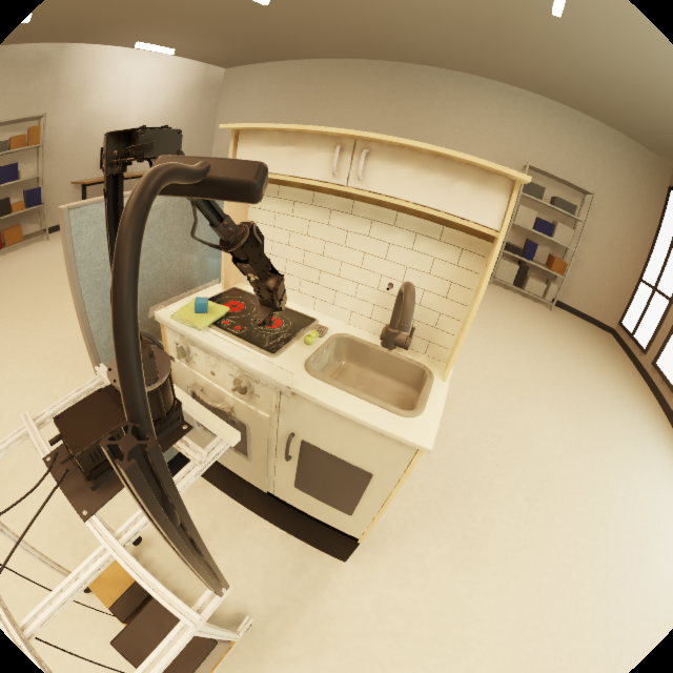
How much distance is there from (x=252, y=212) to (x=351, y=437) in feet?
1.955

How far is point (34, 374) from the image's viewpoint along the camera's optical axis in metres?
1.095

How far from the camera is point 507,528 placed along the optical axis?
3.159ft

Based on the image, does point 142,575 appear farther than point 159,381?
No

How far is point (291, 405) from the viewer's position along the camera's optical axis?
55.9 cm

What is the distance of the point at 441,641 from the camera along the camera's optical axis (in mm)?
578

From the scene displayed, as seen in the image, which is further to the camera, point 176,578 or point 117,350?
point 176,578

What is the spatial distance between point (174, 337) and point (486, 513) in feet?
4.273

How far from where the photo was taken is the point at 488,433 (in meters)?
1.442

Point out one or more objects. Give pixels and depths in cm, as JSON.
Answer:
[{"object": "cabinet door", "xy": [353, 482], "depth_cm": 58.0}, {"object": "tap", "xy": [396, 335], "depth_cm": 66.2}]

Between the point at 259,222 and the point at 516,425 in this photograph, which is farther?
the point at 516,425

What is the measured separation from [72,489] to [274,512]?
67.8 cm

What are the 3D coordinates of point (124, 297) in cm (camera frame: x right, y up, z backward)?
(-8.1, 1.5, -9.8)

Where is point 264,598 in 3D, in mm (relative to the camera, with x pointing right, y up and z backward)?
(-216, -787, -666)

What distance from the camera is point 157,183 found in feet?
0.355

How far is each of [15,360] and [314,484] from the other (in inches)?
76.79

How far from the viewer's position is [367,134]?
0.446 m

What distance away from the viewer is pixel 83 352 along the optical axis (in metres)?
1.351
